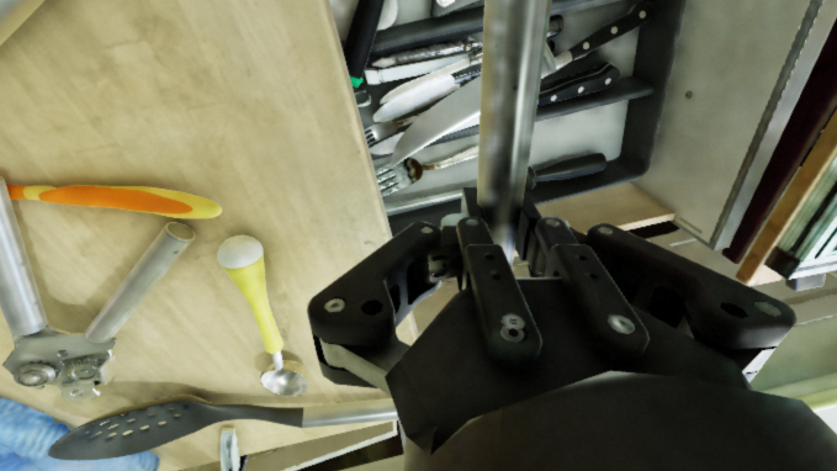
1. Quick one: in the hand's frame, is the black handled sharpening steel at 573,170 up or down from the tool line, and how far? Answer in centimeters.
Down 7.3 centimeters
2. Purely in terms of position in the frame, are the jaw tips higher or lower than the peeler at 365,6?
Lower
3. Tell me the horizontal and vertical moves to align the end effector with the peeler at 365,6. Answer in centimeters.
Left 9.2 centimeters, then up 10.4 centimeters
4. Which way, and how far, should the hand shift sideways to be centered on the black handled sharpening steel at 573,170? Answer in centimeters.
Right 16.0 centimeters
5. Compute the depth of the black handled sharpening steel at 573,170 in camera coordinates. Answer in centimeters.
Around 43.3 centimeters
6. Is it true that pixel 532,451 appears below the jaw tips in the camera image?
Yes
